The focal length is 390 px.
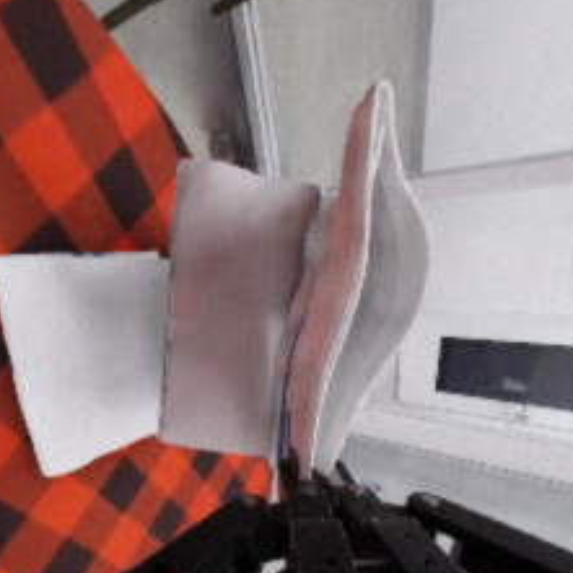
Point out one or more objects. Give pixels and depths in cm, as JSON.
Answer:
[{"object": "white cloth", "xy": [219, 372], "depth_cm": 21.3}]

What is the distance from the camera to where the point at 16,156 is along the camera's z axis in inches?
9.52

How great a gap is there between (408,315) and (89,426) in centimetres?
22.9

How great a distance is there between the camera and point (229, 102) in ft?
5.294

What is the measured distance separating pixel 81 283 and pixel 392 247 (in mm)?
205

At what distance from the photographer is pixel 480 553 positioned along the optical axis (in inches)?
3.67

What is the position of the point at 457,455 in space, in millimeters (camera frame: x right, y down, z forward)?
(670, 693, 1507)

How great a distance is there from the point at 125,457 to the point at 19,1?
0.925 ft

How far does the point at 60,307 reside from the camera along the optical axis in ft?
0.779

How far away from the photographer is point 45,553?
0.209 metres

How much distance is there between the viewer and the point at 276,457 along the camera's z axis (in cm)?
19.4

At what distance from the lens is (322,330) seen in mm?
139

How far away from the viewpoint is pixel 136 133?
320mm

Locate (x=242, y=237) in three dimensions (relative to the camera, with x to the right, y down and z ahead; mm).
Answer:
(-25, -16, 220)
